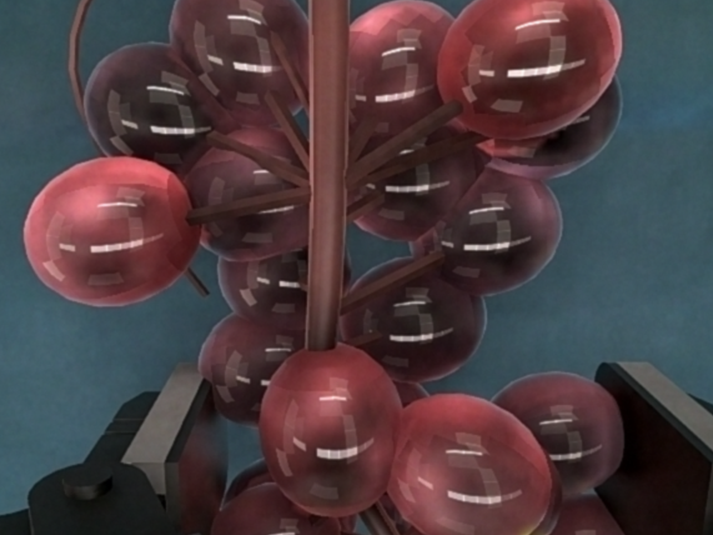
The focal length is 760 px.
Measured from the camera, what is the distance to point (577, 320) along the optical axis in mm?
169

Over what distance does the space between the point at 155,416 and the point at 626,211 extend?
11.2 cm

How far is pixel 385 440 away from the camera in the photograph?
0.092 meters

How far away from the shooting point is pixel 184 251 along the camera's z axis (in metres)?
0.094

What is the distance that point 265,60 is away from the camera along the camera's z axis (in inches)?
3.82

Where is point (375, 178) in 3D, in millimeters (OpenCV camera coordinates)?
(2, -11, 95)

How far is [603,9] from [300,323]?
0.055 m

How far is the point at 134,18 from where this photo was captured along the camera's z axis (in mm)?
152

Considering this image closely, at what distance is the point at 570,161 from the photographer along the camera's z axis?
0.105 metres

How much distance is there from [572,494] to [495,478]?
29mm

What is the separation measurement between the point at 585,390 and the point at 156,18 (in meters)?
0.108

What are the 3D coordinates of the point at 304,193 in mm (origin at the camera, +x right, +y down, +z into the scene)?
(-6, -9, 92)

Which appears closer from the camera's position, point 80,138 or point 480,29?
point 480,29

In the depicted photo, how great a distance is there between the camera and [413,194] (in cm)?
10.1

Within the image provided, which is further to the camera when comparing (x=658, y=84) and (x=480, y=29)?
(x=658, y=84)

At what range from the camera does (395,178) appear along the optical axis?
10.0 centimetres

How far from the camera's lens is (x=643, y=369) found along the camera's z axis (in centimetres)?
11.7

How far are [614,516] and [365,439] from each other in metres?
0.049

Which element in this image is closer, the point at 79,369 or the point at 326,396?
the point at 326,396

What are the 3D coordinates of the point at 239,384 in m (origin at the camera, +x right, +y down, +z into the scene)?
(-0.017, 0.016, 0.106)

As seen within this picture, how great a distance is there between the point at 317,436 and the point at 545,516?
0.109 feet
